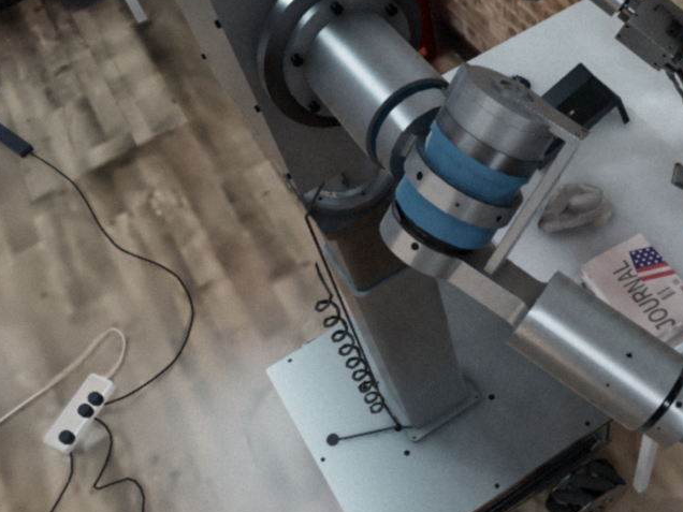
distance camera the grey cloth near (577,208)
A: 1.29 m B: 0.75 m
A: 1.29 m
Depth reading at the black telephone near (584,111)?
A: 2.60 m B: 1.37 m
B: 1.37 m
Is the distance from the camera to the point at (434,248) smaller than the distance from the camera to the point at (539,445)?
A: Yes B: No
A: Yes
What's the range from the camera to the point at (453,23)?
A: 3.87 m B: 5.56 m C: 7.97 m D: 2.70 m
D: 2.70 m
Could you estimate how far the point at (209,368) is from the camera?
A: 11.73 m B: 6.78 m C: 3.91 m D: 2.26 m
D: 2.26 m
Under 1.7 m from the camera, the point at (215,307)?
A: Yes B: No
B: No
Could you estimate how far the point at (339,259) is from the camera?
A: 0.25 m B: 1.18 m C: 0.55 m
B: 1.18 m
